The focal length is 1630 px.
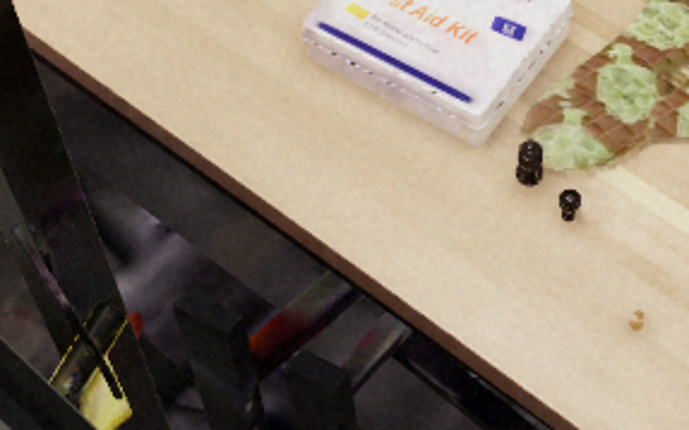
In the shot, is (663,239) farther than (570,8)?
No

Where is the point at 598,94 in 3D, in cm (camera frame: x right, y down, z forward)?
(28.9, -13.6, 184.3)

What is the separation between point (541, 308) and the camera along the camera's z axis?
171.9 centimetres

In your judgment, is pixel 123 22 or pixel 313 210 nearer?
pixel 313 210

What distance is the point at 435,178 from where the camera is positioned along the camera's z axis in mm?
1816

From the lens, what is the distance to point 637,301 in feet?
5.628

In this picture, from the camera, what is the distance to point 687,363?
5.487 feet

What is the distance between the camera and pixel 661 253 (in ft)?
5.724

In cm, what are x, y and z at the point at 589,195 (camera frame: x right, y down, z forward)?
(27.0, -2.1, 179.0)

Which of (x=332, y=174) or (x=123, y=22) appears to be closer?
(x=332, y=174)

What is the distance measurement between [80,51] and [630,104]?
2.125ft

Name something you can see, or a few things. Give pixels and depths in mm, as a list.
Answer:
- white box (442, 68): 1818 mm

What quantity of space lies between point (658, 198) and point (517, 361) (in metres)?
0.257

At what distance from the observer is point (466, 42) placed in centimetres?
183.6

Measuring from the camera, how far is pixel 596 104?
183.7 centimetres

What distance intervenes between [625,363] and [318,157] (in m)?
0.422

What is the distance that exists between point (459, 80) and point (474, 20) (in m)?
0.086

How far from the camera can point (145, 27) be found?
6.426 feet
